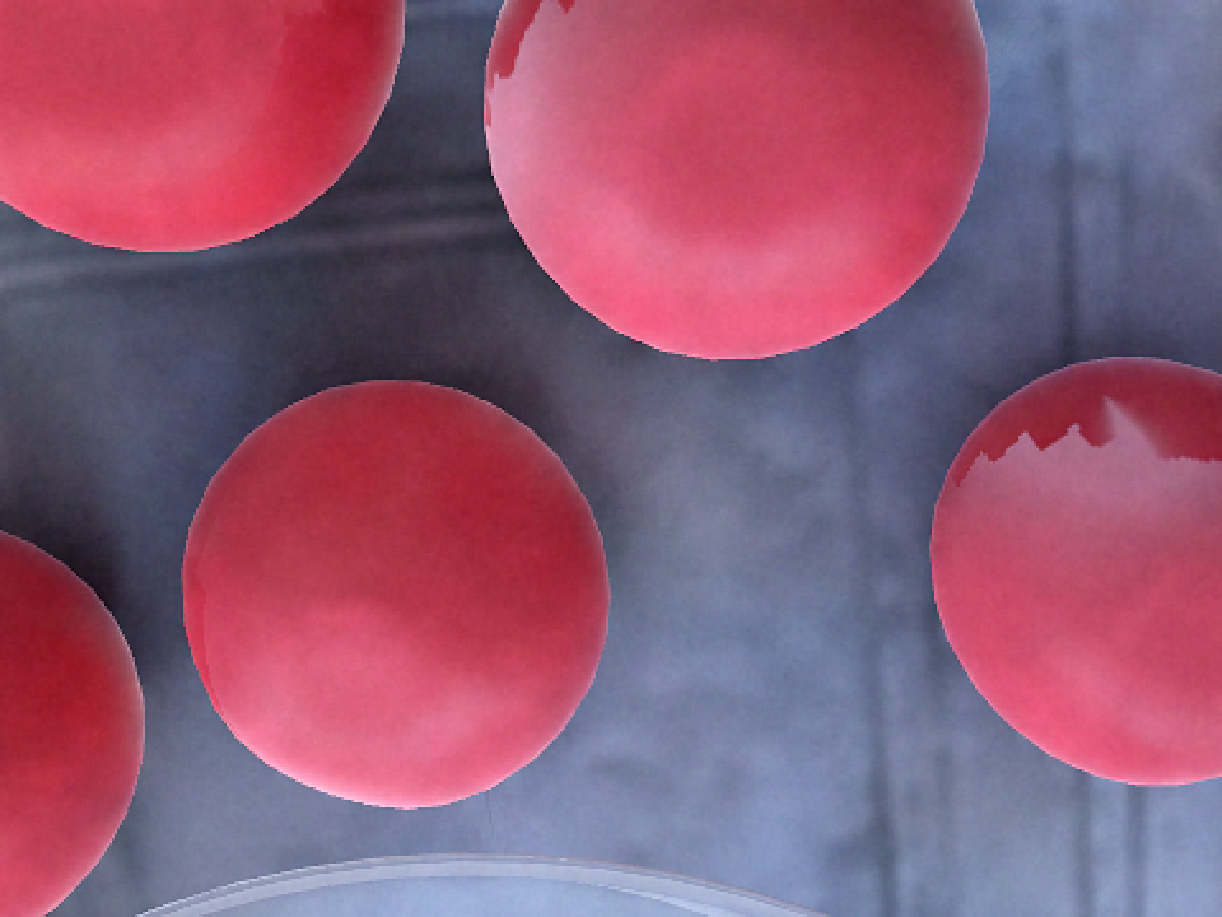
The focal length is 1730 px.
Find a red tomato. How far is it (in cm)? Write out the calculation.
Position in the image: (1121, 546)
Edge pixels: (1148, 356), (1148, 783)
Size in the image = 783 - 356 = 427 px
Actual size ~ 5.4 cm
Depth = focal length * actual size / size in the image = 1730 * 5.4 / 427 = 21.9 cm
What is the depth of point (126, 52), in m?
0.182
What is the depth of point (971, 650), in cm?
22.5
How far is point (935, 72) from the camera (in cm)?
18.9
